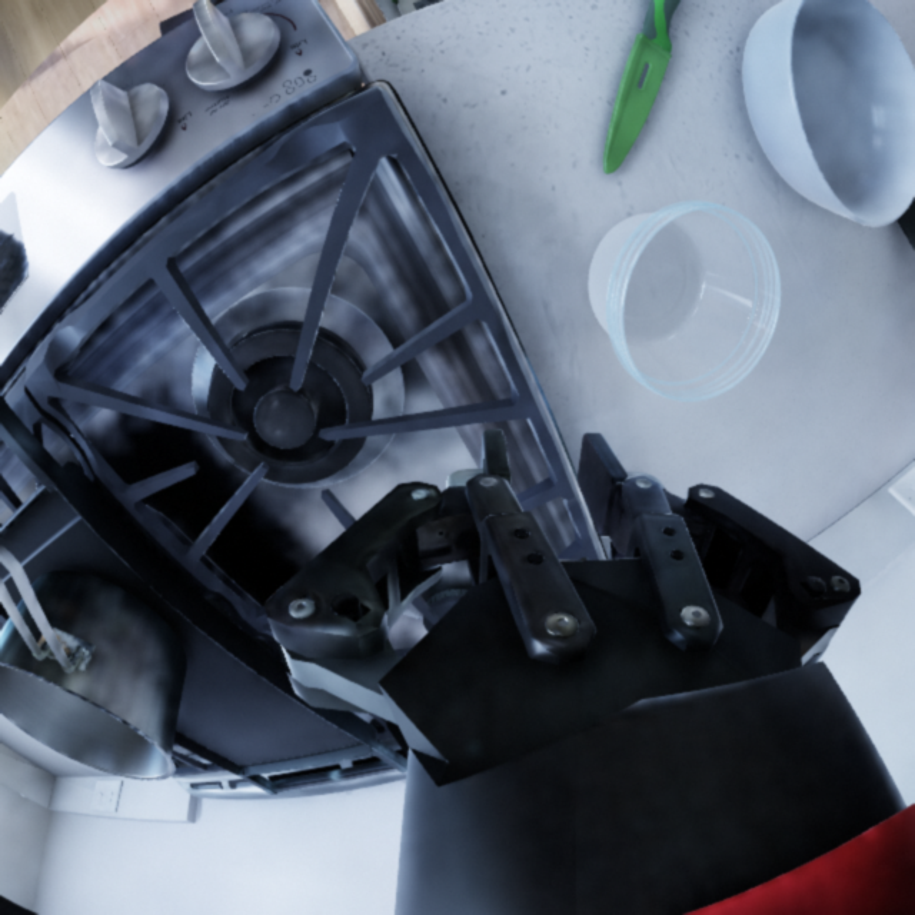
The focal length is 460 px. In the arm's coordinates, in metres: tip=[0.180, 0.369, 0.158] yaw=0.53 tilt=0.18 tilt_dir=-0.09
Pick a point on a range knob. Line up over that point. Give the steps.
Range knob: pixel (219, 57)
Going straight down, the gripper lands at: (478, 346)
Gap right in the image ≈ -0.129 m
Gap up in the image ≈ 0.173 m
Image right, in the arm's axes = (cos(yaw), sin(yaw)) = (cos(0.53), sin(0.53)) = (0.863, 0.506)
Image up, in the arm's axes = (-sin(yaw), cos(yaw)) = (-0.506, 0.863)
Move = gap right × image right + gap up × image up = -0.129 × (0.863, 0.506) + 0.173 × (-0.506, 0.863) = (-0.199, 0.084) m
New position = tip + move = (0.180, 0.369) + (-0.199, 0.084) = (-0.019, 0.453) m
Length of the move = √((-0.199)² + 0.084²) = 0.216 m
Lined up already (within 0.02 m)? 0.216 ≥ 0.02, so no
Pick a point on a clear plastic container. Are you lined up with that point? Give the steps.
Clear plastic container: pixel (706, 316)
Going straight down, the gripper lands at: (478, 346)
Gap right in the image ≈ 0.163 m
Gap up in the image ≈ 0.024 m
Image right, in the arm's axes = (cos(yaw), sin(yaw)) = (cos(0.53), sin(0.53)) = (0.863, 0.506)
Image up, in the arm's axes = (-sin(yaw), cos(yaw)) = (-0.506, 0.863)
Move = gap right × image right + gap up × image up = 0.163 × (0.863, 0.506) + 0.024 × (-0.506, 0.863) = (0.129, 0.103) m
New position = tip + move = (0.180, 0.369) + (0.129, 0.103) = (0.309, 0.472) m
Length of the move = √(0.129² + 0.103²) = 0.165 m
Lined up (within 0.02 m)? 0.165 ≥ 0.02, so no
